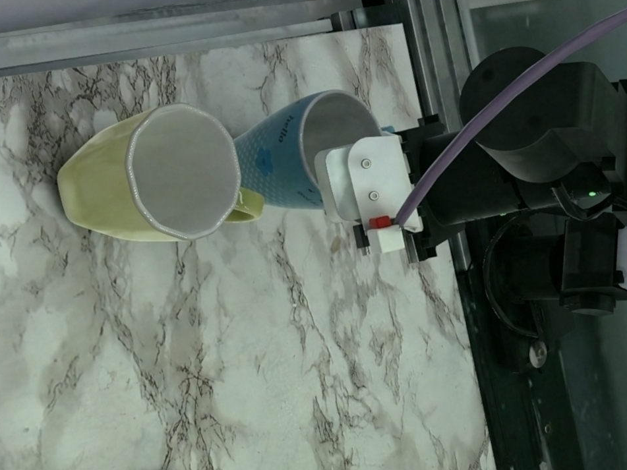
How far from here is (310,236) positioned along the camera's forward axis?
0.809 metres

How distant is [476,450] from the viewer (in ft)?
3.068

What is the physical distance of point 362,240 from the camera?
21.02 inches

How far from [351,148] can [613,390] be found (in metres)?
0.701

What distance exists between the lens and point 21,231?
63.7 centimetres

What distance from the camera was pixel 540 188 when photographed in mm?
566

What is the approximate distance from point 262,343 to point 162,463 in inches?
4.93

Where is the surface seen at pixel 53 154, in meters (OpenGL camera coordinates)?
(-0.177, 0.055, -0.656)

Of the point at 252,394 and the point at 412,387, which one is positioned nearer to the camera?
the point at 252,394

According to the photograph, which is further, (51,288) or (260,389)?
(260,389)

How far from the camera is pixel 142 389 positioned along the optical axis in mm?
690

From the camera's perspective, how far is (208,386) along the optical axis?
0.729m

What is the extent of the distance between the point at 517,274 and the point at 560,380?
0.182 meters

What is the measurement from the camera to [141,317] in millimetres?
694

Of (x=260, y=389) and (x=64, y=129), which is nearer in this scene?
(x=64, y=129)

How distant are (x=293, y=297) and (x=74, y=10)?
0.282 m

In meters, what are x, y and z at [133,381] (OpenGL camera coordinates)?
(-0.128, -0.104, -0.686)

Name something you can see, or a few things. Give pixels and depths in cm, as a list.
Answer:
- yellow-green mug [147,162]: 67.0 cm
